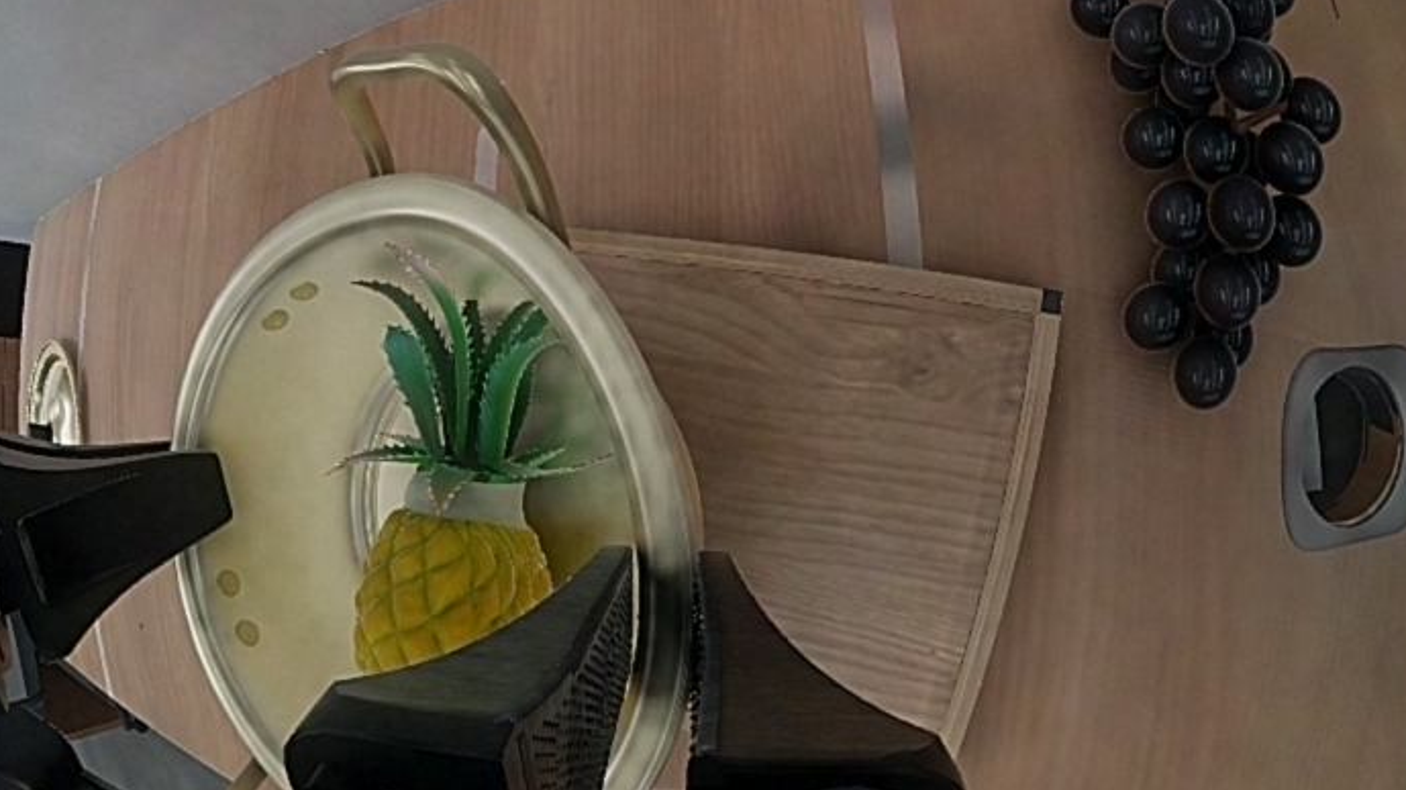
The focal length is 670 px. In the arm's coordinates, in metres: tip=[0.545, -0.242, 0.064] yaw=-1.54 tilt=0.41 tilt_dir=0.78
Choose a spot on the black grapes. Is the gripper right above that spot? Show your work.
Black grapes: pixel (1243, 241)
Where the gripper would land: (763, 515)
Error right in the picture: about 0.135 m
Error up in the picture: about 0.081 m
Picture right, in the arm's axes = (cos(yaw), sin(yaw)) = (cos(-1.54), sin(-1.54)) = (0.031, -1.000)
Picture up, in the arm's axes = (-sin(yaw), cos(yaw)) = (1.000, 0.031)
Move = error right * picture right + error up * picture up = 0.135 * (0.031, -1.000) + 0.081 * (1.000, 0.031) = (0.085, -0.132) m
Target = tip + move = (0.545, -0.242) + (0.085, -0.132) = (0.630, -0.374) m
Distance to move = sqrt(0.085^2 + (-0.132)^2) = 0.157 m
Lined up (within 0.02 m)? 0.157 >= 0.02, so no
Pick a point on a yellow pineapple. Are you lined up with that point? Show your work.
Yellow pineapple: pixel (454, 554)
Where the gripper would land: (763, 515)
Error right in the picture: about -0.056 m
Error up in the picture: about -0.005 m
Picture right, in the arm's axes = (cos(yaw), sin(yaw)) = (cos(-1.54), sin(-1.54)) = (0.031, -1.000)
Picture up, in the arm's axes = (-sin(yaw), cos(yaw)) = (1.000, 0.031)
Move = error right * picture right + error up * picture up = -0.056 * (0.031, -1.000) + (-0.005) * (1.000, 0.031) = (-0.007, 0.056) m
Target = tip + move = (0.545, -0.242) + (-0.007, 0.056) = (0.538, -0.186) m
Distance to move = sqrt((-0.007)^2 + 0.056^2) = 0.056 m
Lined up (within 0.02 m)? 0.056 >= 0.02, so no
